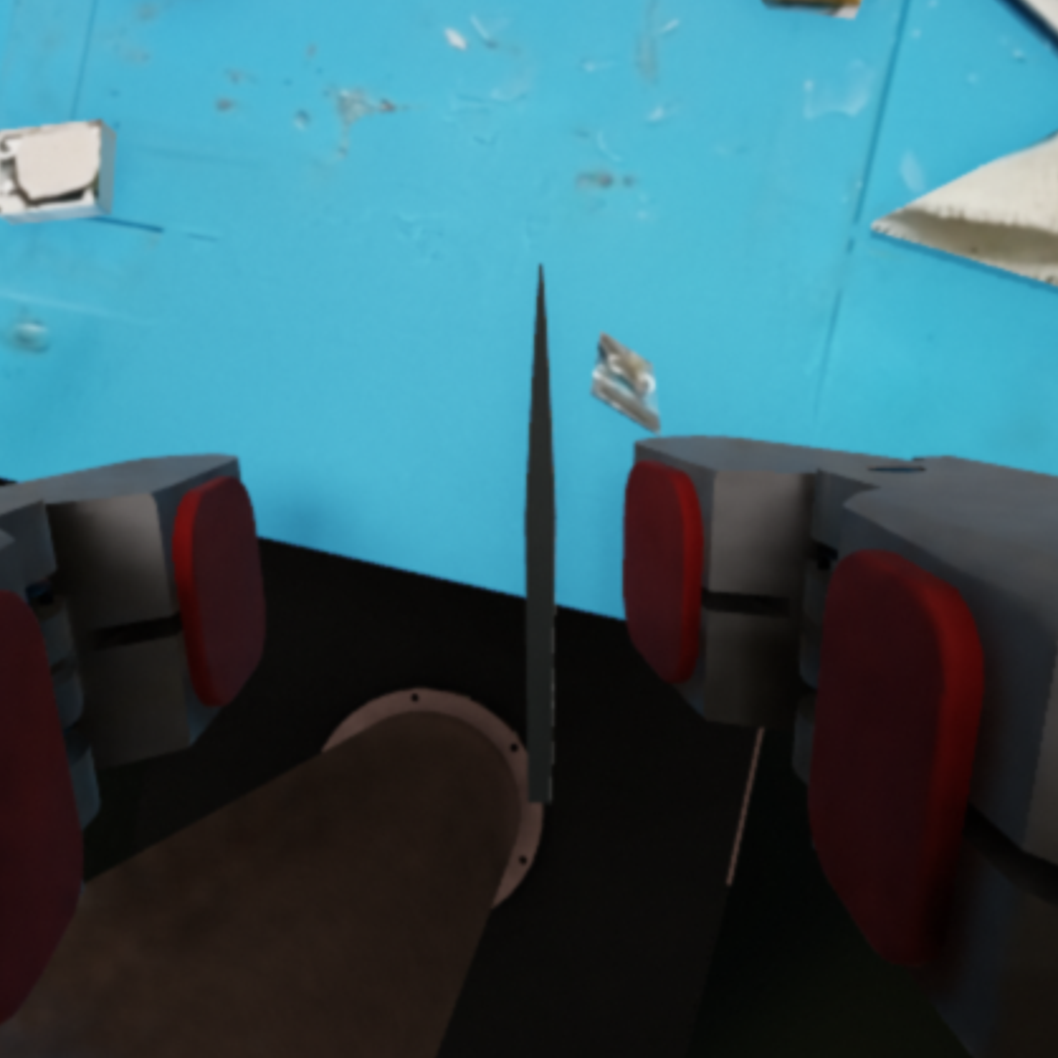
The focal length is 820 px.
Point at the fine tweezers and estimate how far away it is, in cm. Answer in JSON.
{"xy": [540, 406], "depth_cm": 17.9}
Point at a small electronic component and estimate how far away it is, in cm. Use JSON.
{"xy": [79, 165], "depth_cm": 19.2}
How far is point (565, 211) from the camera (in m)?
0.181
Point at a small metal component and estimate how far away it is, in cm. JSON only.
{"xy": [626, 391], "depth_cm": 17.7}
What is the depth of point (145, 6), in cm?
19.5
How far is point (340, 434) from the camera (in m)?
0.189
